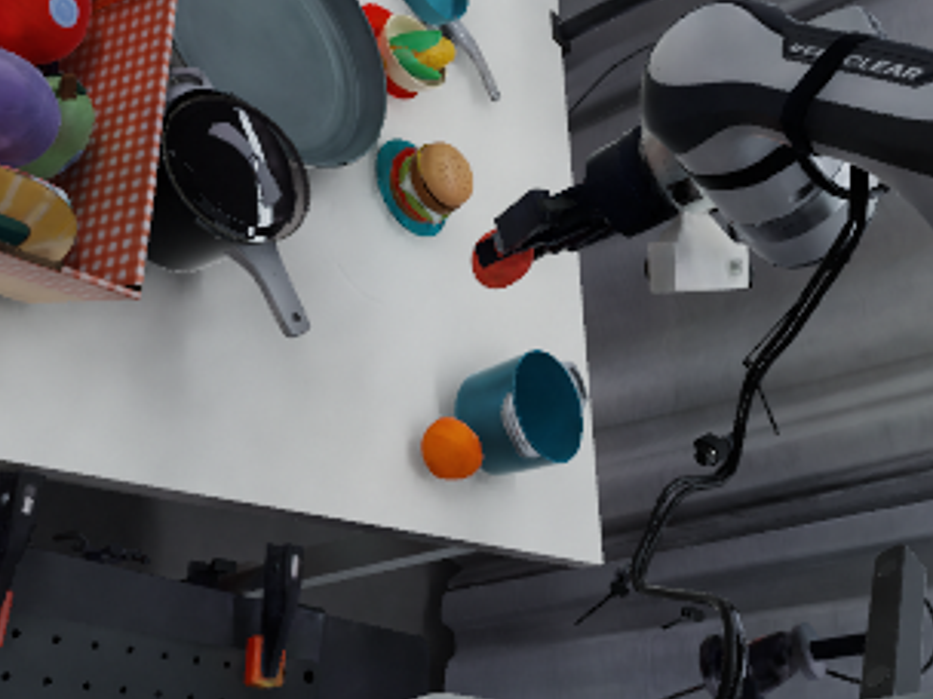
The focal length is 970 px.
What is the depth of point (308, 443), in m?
0.78
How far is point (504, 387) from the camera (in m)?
0.90
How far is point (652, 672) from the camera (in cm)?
158.6
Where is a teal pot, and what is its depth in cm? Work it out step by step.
Location: (538, 403)
Opposite edges: (504, 361), (545, 465)
Apparent size = √((545 - 504)² + (465 - 361)²) = 112 px
Physical size ≈ 10.6 cm
Distance = focal length · physical size / apparent size = 970 · 10.6 / 112 = 91.8 cm
